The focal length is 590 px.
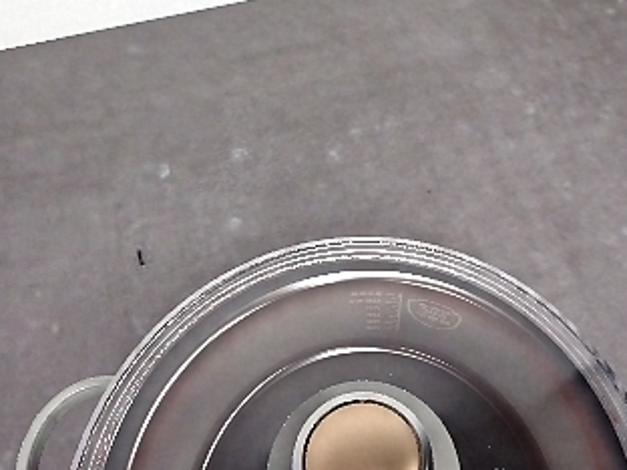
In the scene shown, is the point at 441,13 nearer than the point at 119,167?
No

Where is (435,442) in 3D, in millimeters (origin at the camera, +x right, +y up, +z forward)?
(45, -76, 210)

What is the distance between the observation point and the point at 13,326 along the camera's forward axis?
1.440ft

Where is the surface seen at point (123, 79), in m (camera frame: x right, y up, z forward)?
(-0.173, 0.143, 0.568)

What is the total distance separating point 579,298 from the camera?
410mm

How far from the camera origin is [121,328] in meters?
0.430

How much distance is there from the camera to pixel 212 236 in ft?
1.529

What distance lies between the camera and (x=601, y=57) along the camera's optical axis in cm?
53.7

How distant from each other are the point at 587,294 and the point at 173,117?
14.76 inches

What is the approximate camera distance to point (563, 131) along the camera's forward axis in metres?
0.493

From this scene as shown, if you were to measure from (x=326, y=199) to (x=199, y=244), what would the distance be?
105 mm

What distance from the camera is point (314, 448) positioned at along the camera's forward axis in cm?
18.8

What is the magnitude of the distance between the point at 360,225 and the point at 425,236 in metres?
0.051

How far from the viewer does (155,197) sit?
19.32 inches

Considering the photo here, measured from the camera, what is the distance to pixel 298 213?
18.52 inches

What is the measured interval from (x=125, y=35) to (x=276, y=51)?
152mm

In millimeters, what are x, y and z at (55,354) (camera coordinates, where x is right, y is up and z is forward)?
(-178, -84, 424)

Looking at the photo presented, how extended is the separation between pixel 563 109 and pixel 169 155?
0.345 metres

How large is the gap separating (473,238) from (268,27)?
0.997ft
